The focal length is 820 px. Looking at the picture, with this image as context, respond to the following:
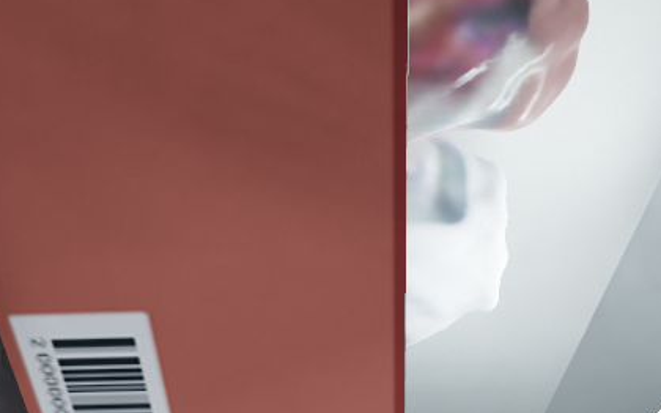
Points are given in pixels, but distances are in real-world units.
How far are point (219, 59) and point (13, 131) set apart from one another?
0.082 feet

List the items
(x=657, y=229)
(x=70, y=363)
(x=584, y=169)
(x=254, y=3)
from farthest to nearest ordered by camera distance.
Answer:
1. (x=657, y=229)
2. (x=584, y=169)
3. (x=70, y=363)
4. (x=254, y=3)

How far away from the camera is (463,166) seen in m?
1.364

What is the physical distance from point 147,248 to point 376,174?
3.0 cm

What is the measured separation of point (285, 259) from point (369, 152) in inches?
0.72

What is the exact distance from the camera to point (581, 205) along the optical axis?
1755 millimetres

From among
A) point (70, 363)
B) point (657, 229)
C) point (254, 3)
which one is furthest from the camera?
point (657, 229)

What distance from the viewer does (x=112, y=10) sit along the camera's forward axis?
0.272ft

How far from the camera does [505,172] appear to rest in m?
1.652

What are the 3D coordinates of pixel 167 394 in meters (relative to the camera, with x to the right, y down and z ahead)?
(-0.022, 0.026, 0.115)

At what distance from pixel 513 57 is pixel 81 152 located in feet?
3.381

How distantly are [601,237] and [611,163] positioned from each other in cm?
29.1

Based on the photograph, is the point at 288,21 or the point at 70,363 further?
the point at 70,363

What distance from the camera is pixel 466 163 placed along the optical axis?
137.4cm

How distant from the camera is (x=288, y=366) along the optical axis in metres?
0.111

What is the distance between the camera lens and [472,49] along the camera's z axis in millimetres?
1035

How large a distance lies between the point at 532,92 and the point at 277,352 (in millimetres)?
1084

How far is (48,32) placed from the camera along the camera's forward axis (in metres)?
0.084

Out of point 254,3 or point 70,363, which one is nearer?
point 254,3

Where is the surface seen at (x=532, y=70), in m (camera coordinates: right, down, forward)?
(0.275, -0.185, 1.110)

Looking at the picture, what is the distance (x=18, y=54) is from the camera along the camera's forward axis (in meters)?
0.086

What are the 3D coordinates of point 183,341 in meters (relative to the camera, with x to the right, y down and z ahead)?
(-0.019, 0.018, 0.109)

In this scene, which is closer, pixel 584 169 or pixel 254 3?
pixel 254 3
